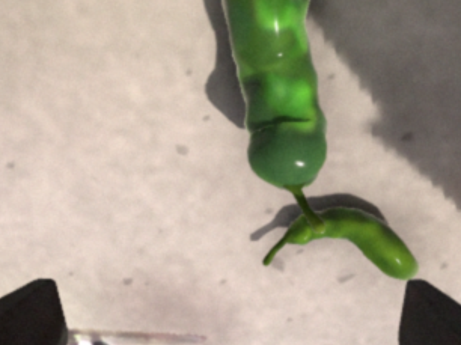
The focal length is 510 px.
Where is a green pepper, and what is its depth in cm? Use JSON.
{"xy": [274, 38], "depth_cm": 18.2}
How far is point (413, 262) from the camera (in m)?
0.242
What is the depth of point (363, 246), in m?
0.241
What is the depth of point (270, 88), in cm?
19.1
